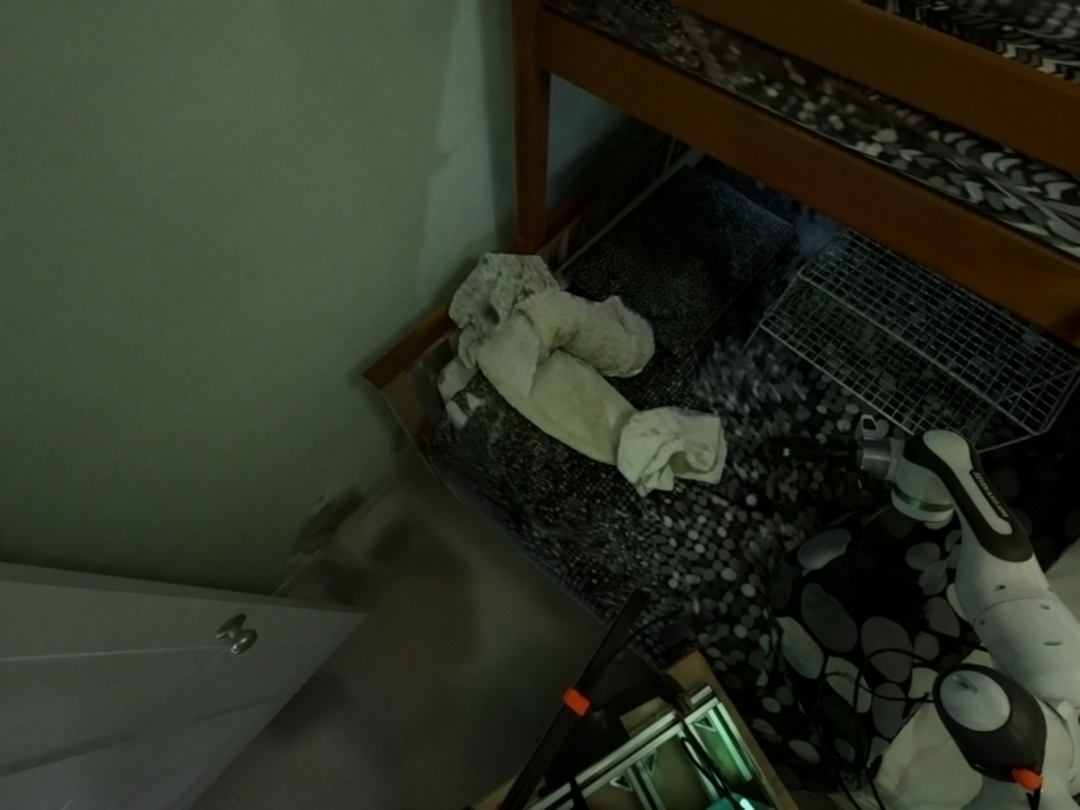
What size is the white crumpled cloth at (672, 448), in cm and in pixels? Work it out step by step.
Actual size: about 26.5 cm
Edges: (617, 458), (724, 439)
Size in the image = sqrt((724 - 617)^2 + (458 - 439)^2) = 109 px
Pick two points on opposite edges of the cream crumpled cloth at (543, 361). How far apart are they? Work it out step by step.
Actual size: about 34.7 cm
Edges: (519, 412), (576, 296)
Size in the image = sqrt((576 - 519)^2 + (412 - 296)^2) = 129 px
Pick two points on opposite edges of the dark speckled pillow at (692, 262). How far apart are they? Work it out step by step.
Actual size: about 45.2 cm
Edges: (633, 208), (733, 300)
Size in the image = sqrt((733 - 633)^2 + (300 - 208)^2) = 136 px
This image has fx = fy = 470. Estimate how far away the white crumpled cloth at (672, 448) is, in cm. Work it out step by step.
Distance from the camera = focal length * actual size / size in the image = 470 * 26.5 / 109 = 114.3 cm
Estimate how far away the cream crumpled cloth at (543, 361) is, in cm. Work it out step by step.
Distance from the camera = focal length * actual size / size in the image = 470 * 34.7 / 129 = 126.4 cm
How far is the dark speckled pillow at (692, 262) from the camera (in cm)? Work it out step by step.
Distance from the camera = focal length * actual size / size in the image = 470 * 45.2 / 136 = 156.2 cm
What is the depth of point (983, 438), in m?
1.281
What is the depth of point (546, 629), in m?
1.754
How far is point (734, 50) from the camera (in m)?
0.678
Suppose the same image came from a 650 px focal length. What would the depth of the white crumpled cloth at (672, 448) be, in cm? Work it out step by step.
Distance from the camera = focal length * actual size / size in the image = 650 * 26.5 / 109 = 158.0 cm
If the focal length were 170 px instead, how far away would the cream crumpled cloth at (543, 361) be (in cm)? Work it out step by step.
Distance from the camera = focal length * actual size / size in the image = 170 * 34.7 / 129 = 45.7 cm
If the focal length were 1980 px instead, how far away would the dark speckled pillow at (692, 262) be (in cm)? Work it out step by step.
Distance from the camera = focal length * actual size / size in the image = 1980 * 45.2 / 136 = 658.1 cm
